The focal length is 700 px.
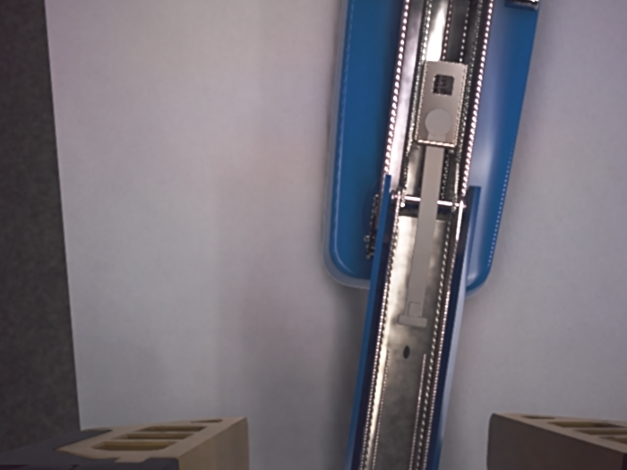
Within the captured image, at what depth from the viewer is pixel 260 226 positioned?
8.38 inches

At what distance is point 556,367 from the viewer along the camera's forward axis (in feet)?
0.692

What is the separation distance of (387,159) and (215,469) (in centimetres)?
10.4

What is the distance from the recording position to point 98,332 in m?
0.213

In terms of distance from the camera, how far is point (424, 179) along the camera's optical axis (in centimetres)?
18.1

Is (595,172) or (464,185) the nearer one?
(464,185)

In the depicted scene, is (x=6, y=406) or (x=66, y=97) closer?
(x=66, y=97)

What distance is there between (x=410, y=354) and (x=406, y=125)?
6.2 cm

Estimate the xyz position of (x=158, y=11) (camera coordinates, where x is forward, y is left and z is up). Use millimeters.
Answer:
(214, 47, 68)

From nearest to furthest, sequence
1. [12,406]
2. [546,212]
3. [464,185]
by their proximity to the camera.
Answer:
[464,185], [546,212], [12,406]

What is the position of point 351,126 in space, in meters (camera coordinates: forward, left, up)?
(0.201, -0.011, 0.031)

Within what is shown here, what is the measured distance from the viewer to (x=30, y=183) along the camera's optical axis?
862 millimetres

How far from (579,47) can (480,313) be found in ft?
0.285

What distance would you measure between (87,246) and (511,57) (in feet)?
0.450

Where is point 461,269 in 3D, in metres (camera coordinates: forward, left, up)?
(0.181, -0.038, -0.009)

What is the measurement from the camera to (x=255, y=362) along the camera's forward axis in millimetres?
212

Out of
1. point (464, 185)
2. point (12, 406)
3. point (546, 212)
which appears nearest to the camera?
point (464, 185)

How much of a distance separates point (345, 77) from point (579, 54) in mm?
73

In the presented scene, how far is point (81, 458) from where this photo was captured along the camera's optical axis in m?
0.089

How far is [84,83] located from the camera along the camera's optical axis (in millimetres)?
214

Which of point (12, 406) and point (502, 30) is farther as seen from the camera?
point (12, 406)

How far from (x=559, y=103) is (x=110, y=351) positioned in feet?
0.511

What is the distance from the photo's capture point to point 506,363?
211 millimetres
